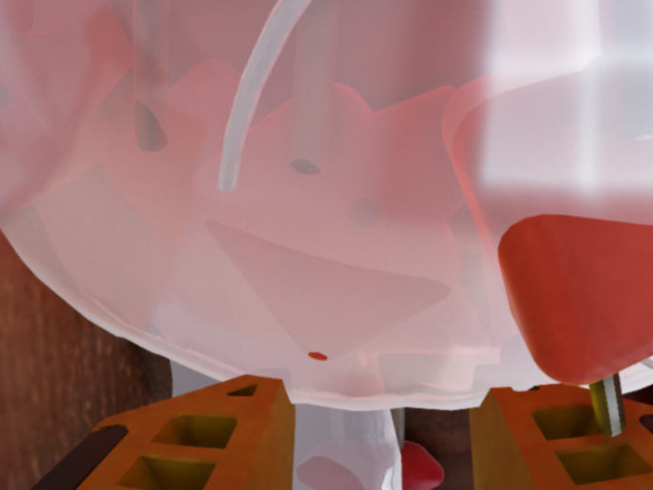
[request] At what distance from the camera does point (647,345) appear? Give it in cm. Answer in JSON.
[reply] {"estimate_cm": 3.5}
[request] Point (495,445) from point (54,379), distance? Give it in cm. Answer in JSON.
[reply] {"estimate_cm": 8.9}
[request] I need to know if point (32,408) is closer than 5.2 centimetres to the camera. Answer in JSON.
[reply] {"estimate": false}
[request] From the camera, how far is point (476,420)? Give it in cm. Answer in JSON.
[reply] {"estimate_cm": 8.5}
